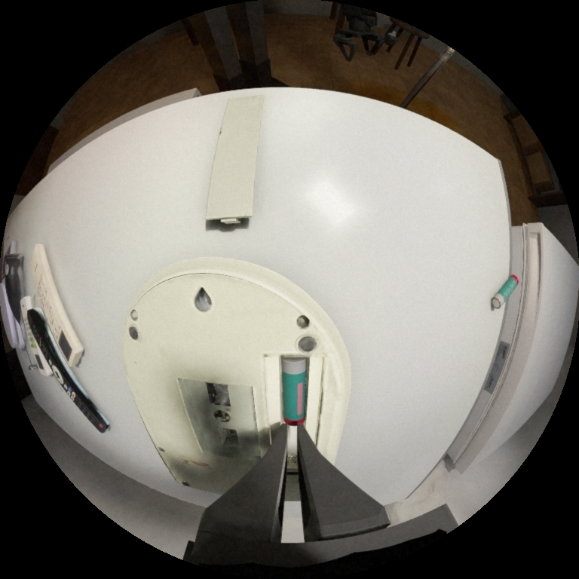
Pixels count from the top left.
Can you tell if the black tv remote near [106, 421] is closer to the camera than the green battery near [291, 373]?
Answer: no
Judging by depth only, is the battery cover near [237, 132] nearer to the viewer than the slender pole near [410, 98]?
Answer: yes
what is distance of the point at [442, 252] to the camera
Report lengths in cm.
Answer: 12.3
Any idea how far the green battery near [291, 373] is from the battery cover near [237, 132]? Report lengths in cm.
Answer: 15.6
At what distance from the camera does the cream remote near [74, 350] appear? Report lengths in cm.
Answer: 11.7
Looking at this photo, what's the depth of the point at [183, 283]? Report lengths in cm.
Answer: 8.9
